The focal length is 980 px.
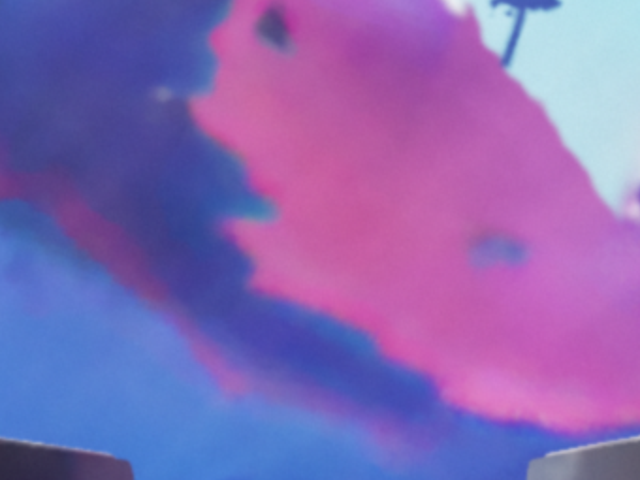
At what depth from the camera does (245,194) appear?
0.691 feet

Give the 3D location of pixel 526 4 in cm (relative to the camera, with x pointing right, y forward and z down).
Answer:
(4.7, 22.2, -5.3)

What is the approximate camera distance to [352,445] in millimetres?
192

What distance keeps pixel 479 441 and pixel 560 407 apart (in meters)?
0.02

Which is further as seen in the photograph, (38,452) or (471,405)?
(471,405)

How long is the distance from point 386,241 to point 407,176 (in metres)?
0.02

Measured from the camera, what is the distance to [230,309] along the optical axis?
0.20 meters

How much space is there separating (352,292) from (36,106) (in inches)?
3.22

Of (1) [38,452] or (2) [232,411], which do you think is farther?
(2) [232,411]

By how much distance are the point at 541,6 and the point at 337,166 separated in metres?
0.06

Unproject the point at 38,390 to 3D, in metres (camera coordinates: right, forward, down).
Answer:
(-0.056, 0.199, 0.030)

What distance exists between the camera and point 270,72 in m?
0.22

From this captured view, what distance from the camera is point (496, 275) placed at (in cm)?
20.2

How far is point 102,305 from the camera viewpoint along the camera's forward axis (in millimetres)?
204

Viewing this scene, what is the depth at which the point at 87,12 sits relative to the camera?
0.23 meters

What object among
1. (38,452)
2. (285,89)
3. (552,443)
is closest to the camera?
(38,452)

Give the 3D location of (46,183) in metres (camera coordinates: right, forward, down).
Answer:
(-0.059, 0.214, -0.012)

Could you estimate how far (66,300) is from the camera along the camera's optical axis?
0.20 meters

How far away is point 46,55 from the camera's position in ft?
0.73

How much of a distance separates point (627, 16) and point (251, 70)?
0.09 m

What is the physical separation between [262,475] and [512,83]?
3.92 inches

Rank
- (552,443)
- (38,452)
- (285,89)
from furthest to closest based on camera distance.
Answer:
(285,89)
(552,443)
(38,452)

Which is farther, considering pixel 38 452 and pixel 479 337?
pixel 479 337
